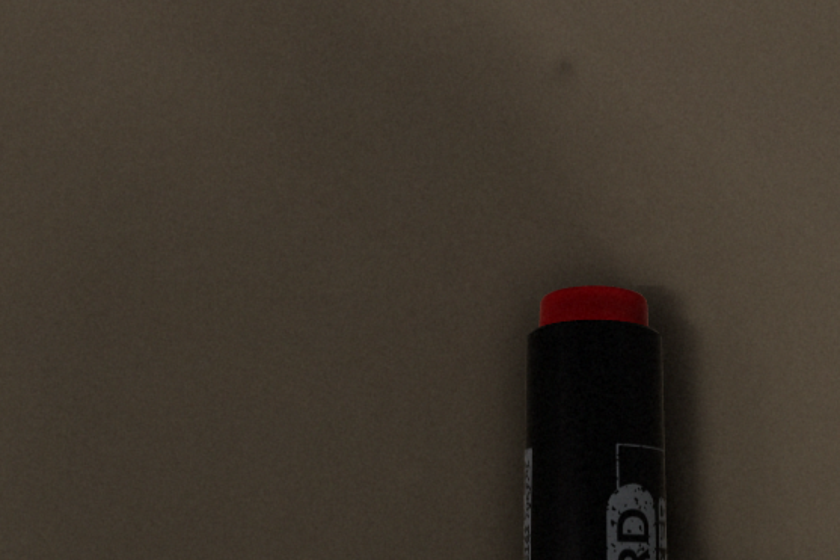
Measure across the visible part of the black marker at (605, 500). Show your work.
True span ≈ 1.8 cm
Edge pixels: (523, 500), (666, 500)
Span in pixels = 666 − 523 = 143 px
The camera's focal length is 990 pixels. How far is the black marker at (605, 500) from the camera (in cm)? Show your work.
Distance = focal length × true span ÷ span in pixels = 990 × 1.8 ÷ 143 = 12.5 cm
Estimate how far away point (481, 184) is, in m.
0.152
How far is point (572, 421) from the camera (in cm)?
12.2
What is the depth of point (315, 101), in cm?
15.7
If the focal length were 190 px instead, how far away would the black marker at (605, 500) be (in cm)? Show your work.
Distance = focal length × true span ÷ span in pixels = 190 × 1.8 ÷ 143 = 2.4 cm
